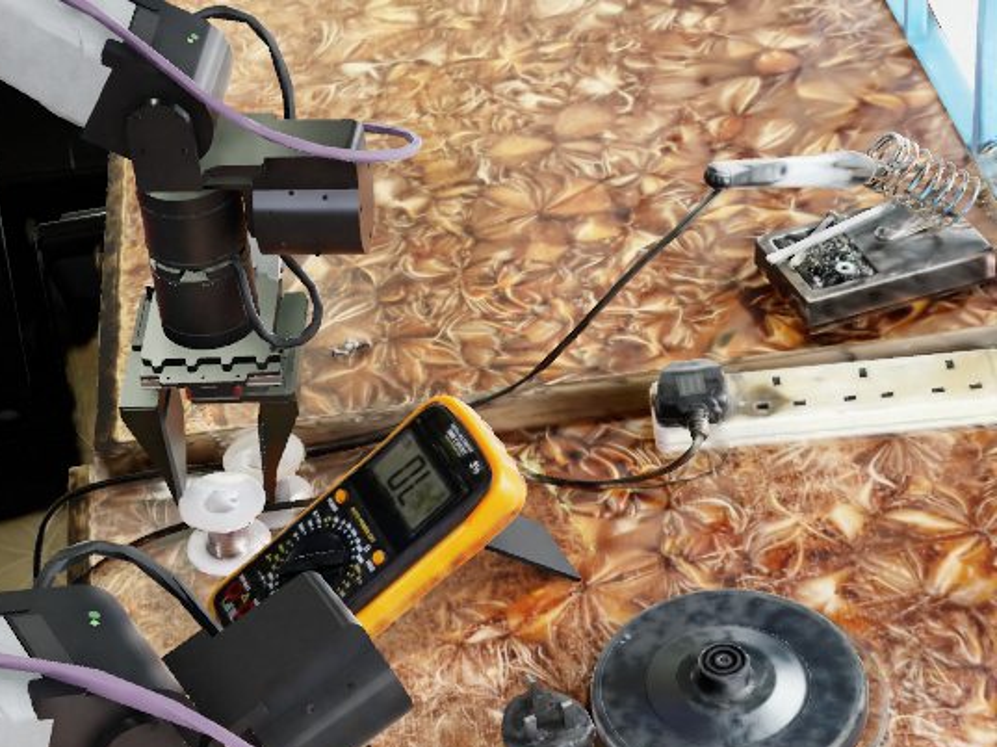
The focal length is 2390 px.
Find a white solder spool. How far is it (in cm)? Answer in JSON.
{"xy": [220, 536], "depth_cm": 140.0}
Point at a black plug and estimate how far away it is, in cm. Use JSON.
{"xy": [704, 391], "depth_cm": 141.3}
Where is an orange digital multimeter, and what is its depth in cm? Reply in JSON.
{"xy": [457, 504], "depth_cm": 128.7}
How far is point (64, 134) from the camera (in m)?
3.169
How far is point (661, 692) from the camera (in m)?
1.279
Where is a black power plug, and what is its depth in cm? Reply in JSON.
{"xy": [544, 736], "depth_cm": 126.4}
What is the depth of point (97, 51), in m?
1.229
